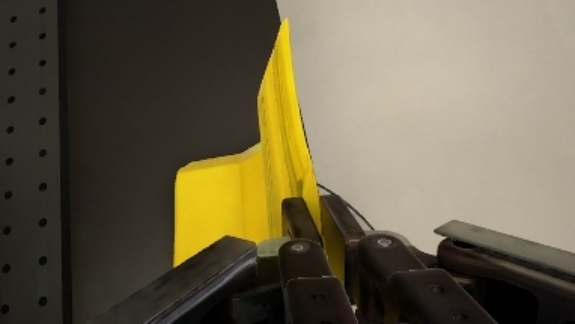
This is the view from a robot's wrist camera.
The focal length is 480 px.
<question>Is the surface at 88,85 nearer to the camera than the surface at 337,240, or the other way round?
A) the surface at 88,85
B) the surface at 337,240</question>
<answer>B</answer>
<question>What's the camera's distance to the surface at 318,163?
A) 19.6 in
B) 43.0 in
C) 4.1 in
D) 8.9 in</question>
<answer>B</answer>
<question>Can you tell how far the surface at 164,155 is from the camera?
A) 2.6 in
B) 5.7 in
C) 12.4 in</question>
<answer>C</answer>
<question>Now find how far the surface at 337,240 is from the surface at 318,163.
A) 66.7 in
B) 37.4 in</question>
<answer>B</answer>
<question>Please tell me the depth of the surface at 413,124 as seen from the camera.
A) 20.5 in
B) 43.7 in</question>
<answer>B</answer>
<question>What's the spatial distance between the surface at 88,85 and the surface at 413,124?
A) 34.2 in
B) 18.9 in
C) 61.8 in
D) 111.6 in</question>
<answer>A</answer>
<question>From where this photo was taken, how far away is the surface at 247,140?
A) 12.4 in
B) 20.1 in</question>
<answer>A</answer>
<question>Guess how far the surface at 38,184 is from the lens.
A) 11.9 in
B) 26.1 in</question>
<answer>A</answer>
